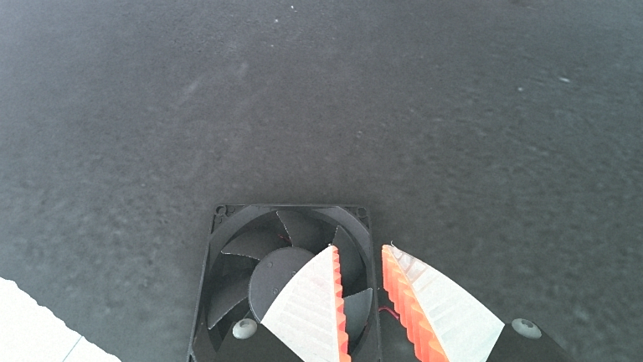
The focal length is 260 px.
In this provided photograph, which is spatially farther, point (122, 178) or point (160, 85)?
point (160, 85)

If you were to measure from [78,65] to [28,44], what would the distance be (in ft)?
0.225

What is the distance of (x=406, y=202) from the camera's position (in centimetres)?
18.0

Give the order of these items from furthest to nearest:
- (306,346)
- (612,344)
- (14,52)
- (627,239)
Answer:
(14,52) → (627,239) → (612,344) → (306,346)

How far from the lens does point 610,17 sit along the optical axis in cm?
25.2

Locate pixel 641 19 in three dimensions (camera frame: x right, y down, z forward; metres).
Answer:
(0.303, -0.152, 0.249)

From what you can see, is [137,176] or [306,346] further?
[137,176]

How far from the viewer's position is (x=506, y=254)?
16.4cm

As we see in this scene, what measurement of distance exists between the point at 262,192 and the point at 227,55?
145 millimetres

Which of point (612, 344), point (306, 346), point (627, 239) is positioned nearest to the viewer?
point (306, 346)

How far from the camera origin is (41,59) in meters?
0.249

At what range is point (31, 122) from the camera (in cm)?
21.8

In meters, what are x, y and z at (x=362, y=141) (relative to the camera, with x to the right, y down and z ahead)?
(0.031, -0.030, 0.202)

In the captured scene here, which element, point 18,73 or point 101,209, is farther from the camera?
point 18,73

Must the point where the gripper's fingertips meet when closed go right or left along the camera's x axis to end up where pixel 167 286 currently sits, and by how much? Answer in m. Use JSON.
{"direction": "left", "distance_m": 0.107}

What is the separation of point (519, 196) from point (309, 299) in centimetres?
17.9

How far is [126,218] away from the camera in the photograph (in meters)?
0.181

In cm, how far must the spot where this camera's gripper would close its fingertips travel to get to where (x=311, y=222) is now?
7.1

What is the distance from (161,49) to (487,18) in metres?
0.315

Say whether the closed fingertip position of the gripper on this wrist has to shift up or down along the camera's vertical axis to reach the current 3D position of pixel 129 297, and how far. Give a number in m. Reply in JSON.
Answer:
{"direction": "down", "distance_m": 0.041}

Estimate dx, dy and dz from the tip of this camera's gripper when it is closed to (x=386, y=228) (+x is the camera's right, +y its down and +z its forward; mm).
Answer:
(30, 1, 79)

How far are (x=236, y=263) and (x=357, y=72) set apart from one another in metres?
0.182

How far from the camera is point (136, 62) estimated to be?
0.244 m

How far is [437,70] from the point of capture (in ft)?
0.753

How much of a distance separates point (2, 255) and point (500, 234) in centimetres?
32.4

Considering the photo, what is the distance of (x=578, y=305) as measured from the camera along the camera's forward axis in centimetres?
15.1

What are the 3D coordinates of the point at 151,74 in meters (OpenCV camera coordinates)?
(-0.152, -0.095, 0.237)
